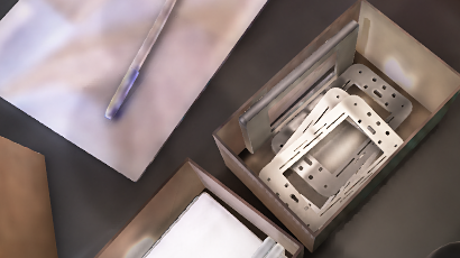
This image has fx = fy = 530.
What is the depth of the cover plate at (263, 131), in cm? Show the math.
Physical span: about 12.2 cm
Edges: (243, 137), (357, 34)
Apparent span = sqrt((357 - 243)^2 + (137 - 34)^2) = 154 px
Distance from the camera = focal length * physical span / apparent span = 530 * 12.2 / 154 = 42.0 cm
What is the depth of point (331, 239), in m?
0.42
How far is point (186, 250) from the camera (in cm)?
40.2
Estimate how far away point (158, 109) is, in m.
0.47
